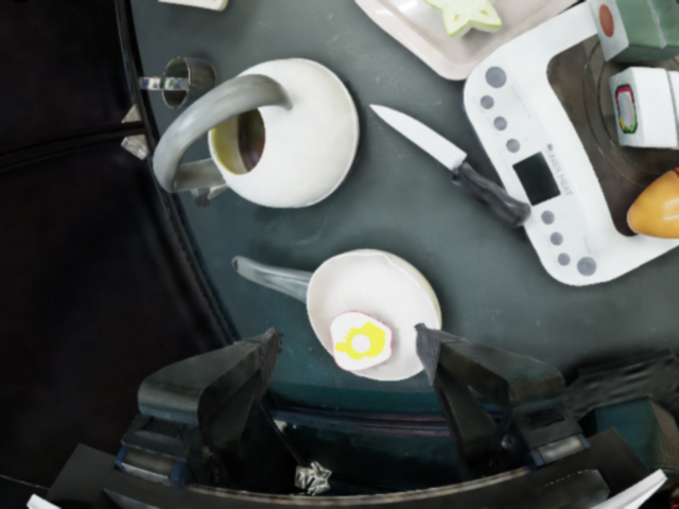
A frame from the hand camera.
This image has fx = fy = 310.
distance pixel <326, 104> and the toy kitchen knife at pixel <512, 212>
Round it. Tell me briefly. Roughly 13 cm.
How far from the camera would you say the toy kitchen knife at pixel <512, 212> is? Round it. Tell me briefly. Around 16 cm.
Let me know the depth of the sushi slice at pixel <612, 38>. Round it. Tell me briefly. Estimated at 8 cm.
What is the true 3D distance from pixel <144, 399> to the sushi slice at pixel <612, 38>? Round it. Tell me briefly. approx 24 cm
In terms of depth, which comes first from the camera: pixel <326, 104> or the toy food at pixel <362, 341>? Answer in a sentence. Pixel <326, 104> sits closer.
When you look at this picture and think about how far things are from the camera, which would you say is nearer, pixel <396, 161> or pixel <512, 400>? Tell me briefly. Going with pixel <512, 400>.
